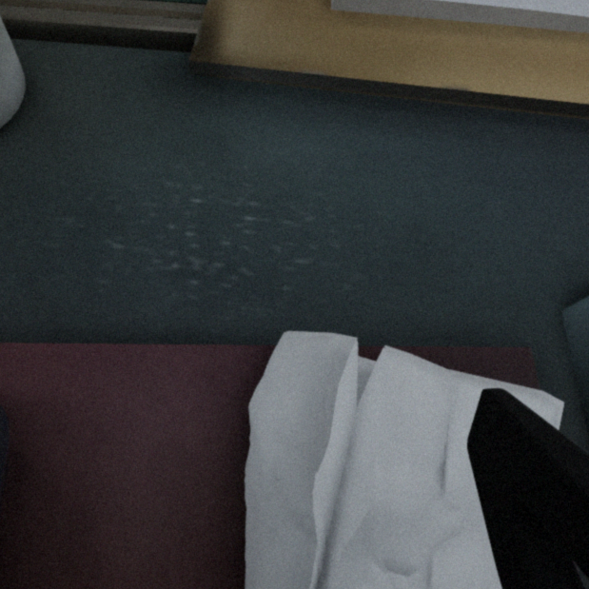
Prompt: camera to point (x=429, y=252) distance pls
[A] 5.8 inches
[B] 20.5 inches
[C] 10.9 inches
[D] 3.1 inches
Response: C

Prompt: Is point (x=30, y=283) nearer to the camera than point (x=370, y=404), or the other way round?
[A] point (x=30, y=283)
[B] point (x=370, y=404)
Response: B

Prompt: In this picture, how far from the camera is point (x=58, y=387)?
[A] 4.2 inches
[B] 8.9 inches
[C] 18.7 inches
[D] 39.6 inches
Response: B

